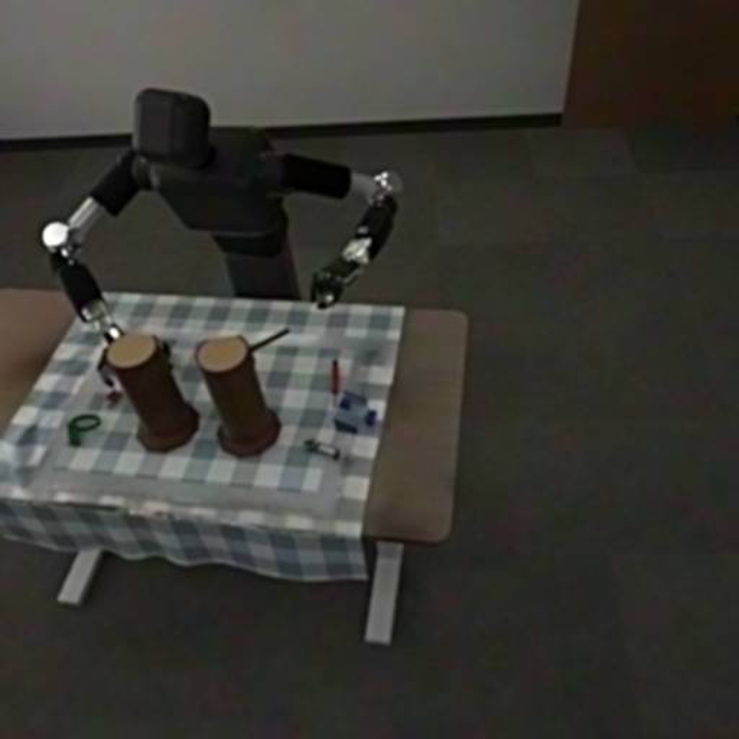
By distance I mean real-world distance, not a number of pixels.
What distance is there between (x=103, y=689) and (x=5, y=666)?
32.2 cm

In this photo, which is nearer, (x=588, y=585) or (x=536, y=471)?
(x=588, y=585)

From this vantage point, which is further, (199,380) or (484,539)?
(484,539)

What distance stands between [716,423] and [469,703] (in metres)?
1.287

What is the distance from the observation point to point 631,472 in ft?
7.424

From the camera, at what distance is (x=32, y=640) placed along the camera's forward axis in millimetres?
2045

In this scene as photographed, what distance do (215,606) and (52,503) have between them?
0.762 m

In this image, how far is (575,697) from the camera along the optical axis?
1.824 metres

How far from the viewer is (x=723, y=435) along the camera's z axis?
2.331 metres

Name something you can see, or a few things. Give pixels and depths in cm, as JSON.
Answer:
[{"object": "brown column", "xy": [228, 364], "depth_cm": 135.2}]

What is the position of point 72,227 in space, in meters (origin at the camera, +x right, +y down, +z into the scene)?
(-0.733, -0.351, 1.686)

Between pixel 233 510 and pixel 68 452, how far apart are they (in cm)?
43.9

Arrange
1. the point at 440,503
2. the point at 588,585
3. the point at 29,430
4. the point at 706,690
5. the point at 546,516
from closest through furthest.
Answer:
1. the point at 440,503
2. the point at 29,430
3. the point at 706,690
4. the point at 588,585
5. the point at 546,516

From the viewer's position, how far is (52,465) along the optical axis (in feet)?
5.076

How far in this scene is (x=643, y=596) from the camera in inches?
78.28

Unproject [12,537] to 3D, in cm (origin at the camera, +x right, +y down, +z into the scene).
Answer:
(-86.1, 40.5, 164.5)

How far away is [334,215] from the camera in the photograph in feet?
10.943

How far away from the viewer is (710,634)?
6.248 feet
